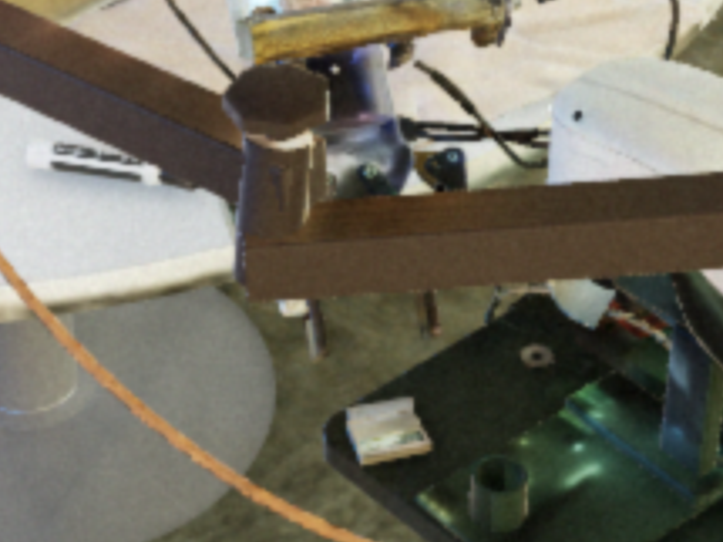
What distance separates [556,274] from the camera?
83.7cm

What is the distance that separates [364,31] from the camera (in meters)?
1.229

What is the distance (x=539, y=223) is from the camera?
32.46 inches

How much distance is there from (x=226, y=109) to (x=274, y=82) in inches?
0.74

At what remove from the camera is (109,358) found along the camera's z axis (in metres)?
2.467

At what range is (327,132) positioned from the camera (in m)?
1.299

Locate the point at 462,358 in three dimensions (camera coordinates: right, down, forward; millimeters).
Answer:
(59, 51, 1382)

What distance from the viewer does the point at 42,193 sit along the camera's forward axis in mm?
1538

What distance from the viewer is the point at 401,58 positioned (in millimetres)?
1252

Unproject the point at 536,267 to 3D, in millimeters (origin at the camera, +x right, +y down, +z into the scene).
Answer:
(62, -1, 834)

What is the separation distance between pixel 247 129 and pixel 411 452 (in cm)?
54.7

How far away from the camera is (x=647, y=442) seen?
4.290ft

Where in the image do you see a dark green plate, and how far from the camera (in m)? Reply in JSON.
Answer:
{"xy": [617, 459], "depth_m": 1.310}
